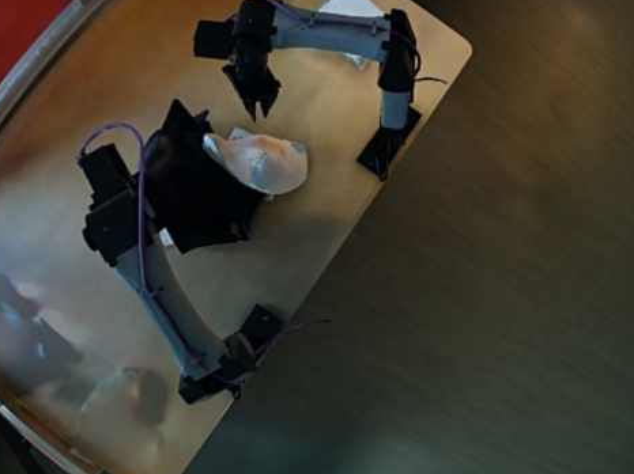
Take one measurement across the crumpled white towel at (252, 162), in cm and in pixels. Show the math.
Real size ≈ 12.2 cm
Edge pixels: (247, 187), (260, 134)
Apparent size = √((260 - 247)² + (187 - 134)²) = 55 px
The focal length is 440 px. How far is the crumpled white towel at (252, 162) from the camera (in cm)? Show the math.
Depth = focal length × real size / apparent size = 440 × 12.2 / 55 = 97.6 cm
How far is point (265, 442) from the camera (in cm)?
157.6
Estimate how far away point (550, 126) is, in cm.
209.3
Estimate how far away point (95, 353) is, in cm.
87.3
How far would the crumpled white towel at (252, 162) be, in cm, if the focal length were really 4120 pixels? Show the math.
Depth = focal length × real size / apparent size = 4120 × 12.2 / 55 = 913.9 cm
